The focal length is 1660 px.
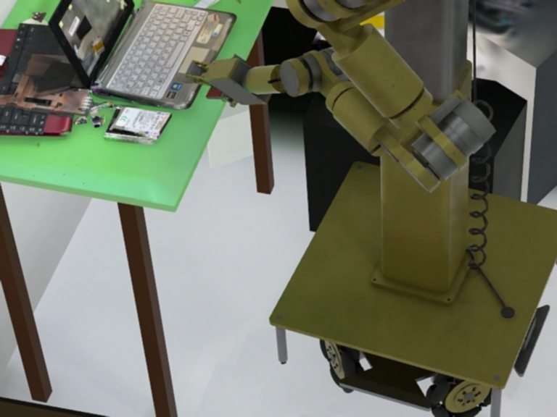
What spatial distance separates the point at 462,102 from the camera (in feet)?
8.52

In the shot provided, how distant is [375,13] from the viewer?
2443 millimetres

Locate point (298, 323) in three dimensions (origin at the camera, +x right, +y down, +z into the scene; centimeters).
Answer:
(4.0, 23.5, 335.9)

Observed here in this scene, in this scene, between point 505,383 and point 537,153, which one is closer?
point 505,383

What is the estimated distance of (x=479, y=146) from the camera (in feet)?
8.51

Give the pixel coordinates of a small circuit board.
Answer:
(93, 113)

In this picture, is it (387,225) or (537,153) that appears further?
(537,153)

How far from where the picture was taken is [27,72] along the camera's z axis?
125.72 inches

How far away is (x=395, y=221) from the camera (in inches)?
129.07

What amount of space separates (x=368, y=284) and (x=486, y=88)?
0.58 meters

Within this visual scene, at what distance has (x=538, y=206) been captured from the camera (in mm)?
3551

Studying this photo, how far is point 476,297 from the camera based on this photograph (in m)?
3.38

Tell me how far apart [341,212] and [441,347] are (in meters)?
0.43

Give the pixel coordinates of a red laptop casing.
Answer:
(56, 121)

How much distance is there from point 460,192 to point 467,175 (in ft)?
0.14

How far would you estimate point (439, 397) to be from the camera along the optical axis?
3401 millimetres

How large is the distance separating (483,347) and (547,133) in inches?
28.01

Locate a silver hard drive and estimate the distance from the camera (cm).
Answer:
[141, 131], 309.4 cm

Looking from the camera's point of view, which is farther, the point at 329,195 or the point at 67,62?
the point at 329,195

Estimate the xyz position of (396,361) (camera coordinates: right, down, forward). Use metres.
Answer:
(0.245, 0.319, 3.450)
